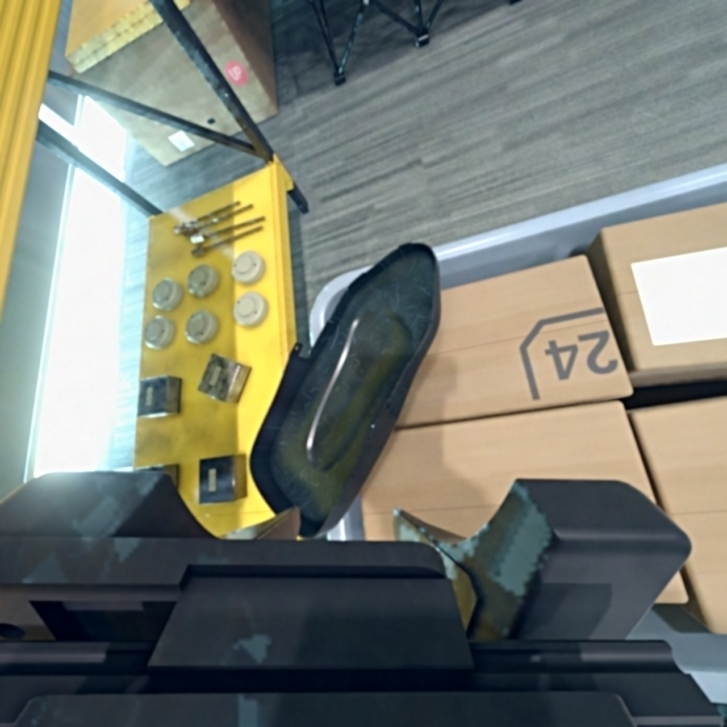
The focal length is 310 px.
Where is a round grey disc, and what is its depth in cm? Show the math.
Position in the image: (200, 324)
Edges: (196, 343), (207, 310)
Span in pixels = sqrt((207 - 196)^2 + (343 - 310)^2) = 35 px
Physical span ≈ 9.1 cm
Depth = focal length * physical span / span in pixels = 310 * 9.1 / 35 = 80.6 cm
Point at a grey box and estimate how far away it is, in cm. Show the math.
Position in the image: (158, 398)
Edges: (138, 394), (181, 397)
Span in pixels = sqrt((181 - 138)^2 + (397 - 394)^2) = 43 px
Physical span ≈ 10.9 cm
Depth = focal length * physical span / span in pixels = 310 * 10.9 / 43 = 78.6 cm
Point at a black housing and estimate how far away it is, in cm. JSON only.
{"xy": [324, 471], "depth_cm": 34.1}
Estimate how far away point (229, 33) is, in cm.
100.5
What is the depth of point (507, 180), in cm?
90.5
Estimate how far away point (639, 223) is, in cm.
29.6
